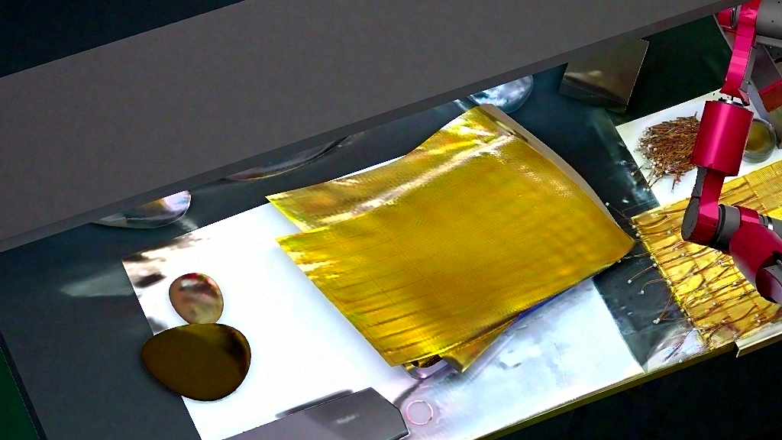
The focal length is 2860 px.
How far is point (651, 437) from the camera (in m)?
4.965
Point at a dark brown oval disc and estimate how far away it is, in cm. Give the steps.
Position in the image: (188, 350)
Endpoints: (142, 362), (250, 362)
Apparent size = 250 − 142 = 108 px
True size ≈ 16.0 cm
Depth = focal length × true size / apparent size = 2860 × 16.0 / 108 = 423.7 cm
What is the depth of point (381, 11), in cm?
356.1
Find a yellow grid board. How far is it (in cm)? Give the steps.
Position in the image: (717, 282)
Endpoints: (649, 210), (734, 340)
Apparent size = √((734 − 649)² + (340 − 210)²) = 155 px
True size ≈ 25.1 cm
Depth = focal length × true size / apparent size = 2860 × 25.1 / 155 = 463.1 cm
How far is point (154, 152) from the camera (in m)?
3.426
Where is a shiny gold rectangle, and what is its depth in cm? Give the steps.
Position in the image: (416, 297)
Endpoints: (335, 306), (588, 196)
Apparent size = √((588 − 335)² + (306 − 196)²) = 276 px
True size ≈ 44.2 cm
Depth = focal length × true size / apparent size = 2860 × 44.2 / 276 = 458.0 cm
